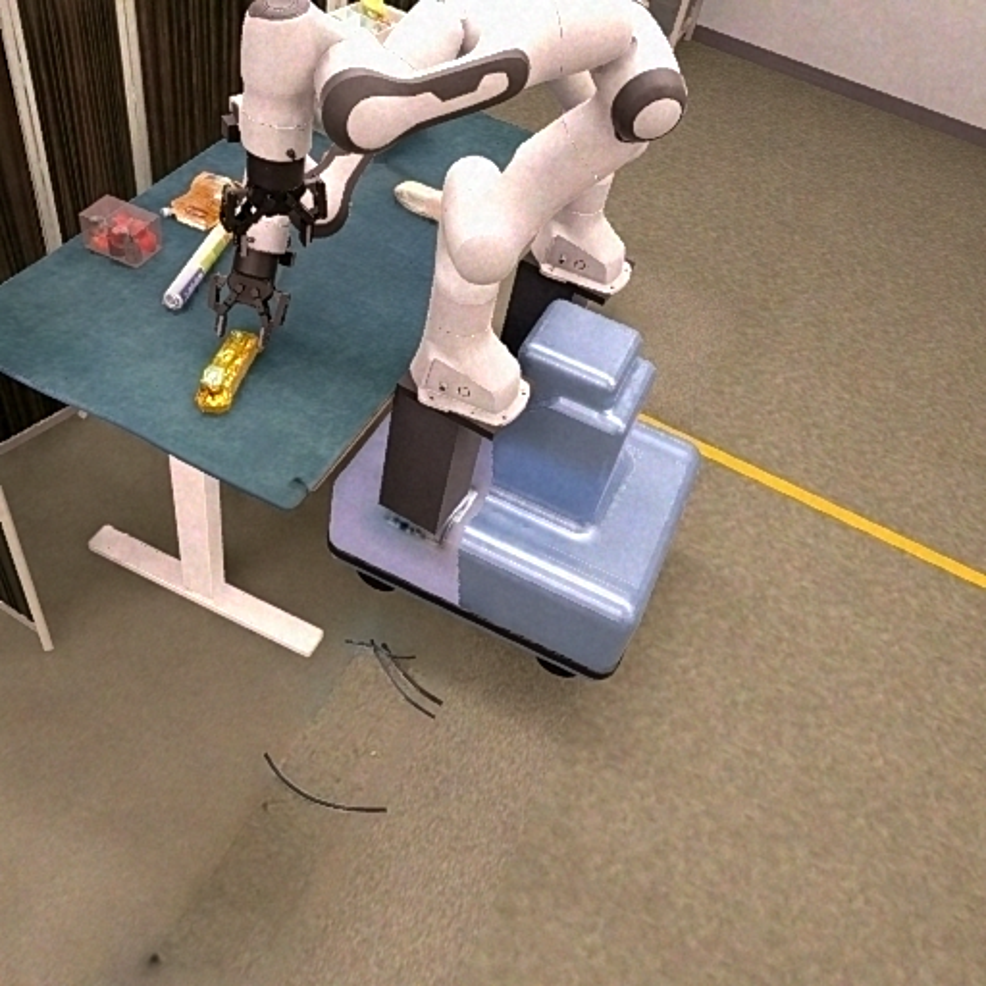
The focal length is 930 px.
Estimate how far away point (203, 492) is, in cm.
186.3
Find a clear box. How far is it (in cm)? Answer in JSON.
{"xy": [126, 237], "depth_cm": 172.8}
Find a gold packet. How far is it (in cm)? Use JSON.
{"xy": [232, 361], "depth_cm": 159.7}
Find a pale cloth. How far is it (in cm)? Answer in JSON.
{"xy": [420, 203], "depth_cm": 205.3}
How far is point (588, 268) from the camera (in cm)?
196.5
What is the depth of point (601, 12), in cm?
114.8
